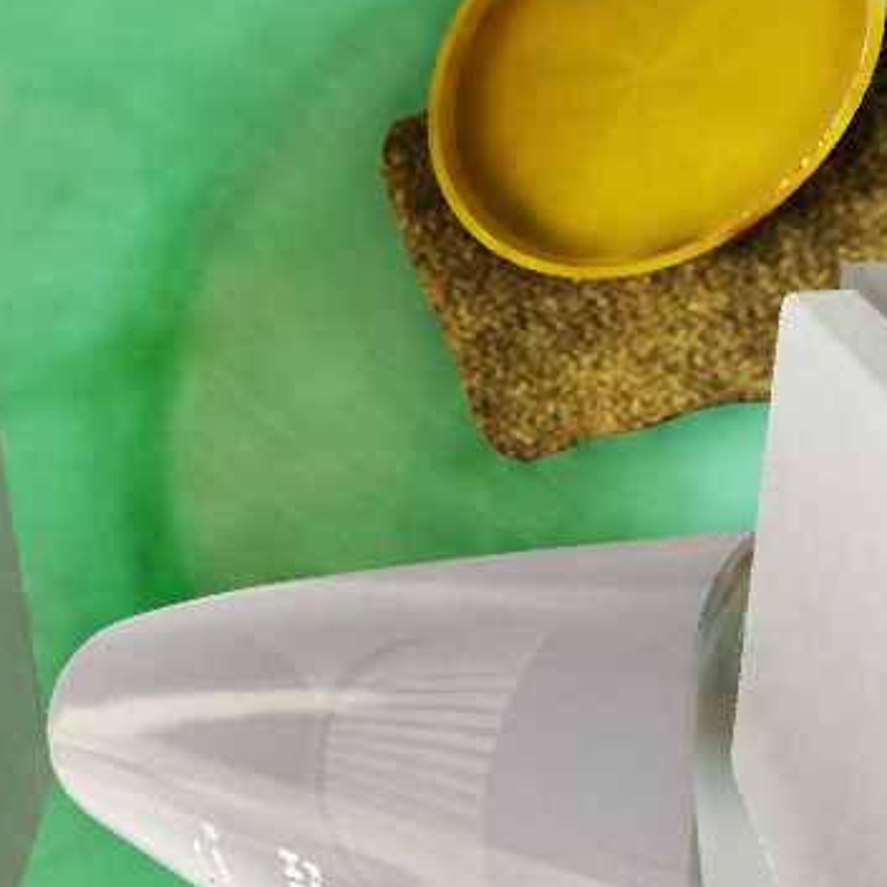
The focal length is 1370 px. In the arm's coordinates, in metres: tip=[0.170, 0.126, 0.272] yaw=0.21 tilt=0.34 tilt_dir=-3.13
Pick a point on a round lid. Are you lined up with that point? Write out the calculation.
Round lid: pixel (653, 102)
Spot straight below the gripper: (738, 118)
Offset right in the picture ~ -0.014 m
Offset up in the picture ~ 0.003 m
Picture right, in the arm's axes = (cos(yaw), sin(yaw)) = (cos(0.21), sin(0.21)) = (0.978, 0.208)
Picture up, in the arm's axes = (-sin(yaw), cos(yaw)) = (-0.208, 0.978)
Move = offset right * picture right + offset up * picture up = -0.014 * (0.978, 0.208) + 0.003 * (-0.208, 0.978) = (-0.014, 0.000) m
Target = tip + move = (0.170, 0.126) + (-0.014, 0.000) = (0.156, 0.126) m
Distance to move = sqrt((-0.014)**2 + 0.000**2) = 0.014 m
Lined up (within 0.02 m)? 0.014 < 0.02, so yes
